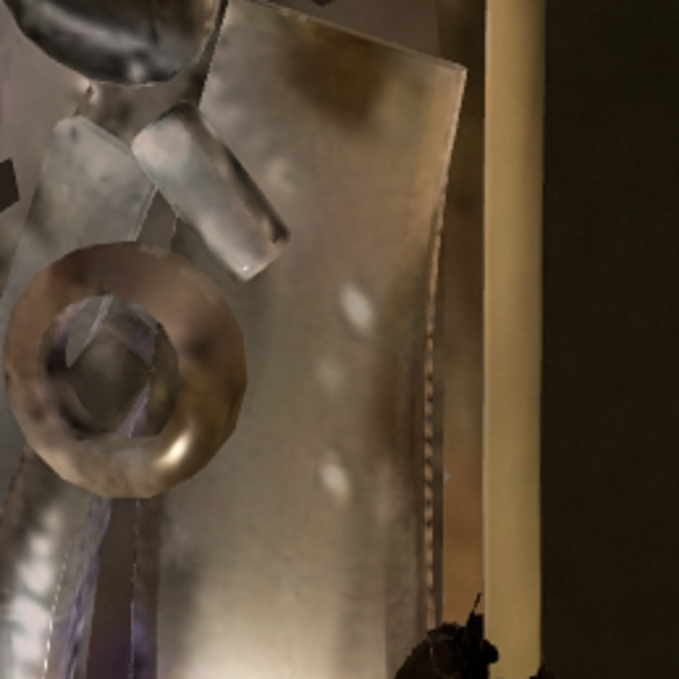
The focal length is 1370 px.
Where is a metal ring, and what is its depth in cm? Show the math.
Pixel: (137, 273)
Endpoints: (68, 254), (181, 481)
Apparent span = √((181 - 68)² + (481 - 254)²) = 254 px
Real span ≈ 2.1 cm
Depth = focal length · real span / apparent span = 1370 · 2.1 / 254 = 11.3 cm
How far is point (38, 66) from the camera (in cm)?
13.0
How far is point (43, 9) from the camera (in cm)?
10.6
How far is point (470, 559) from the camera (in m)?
0.151
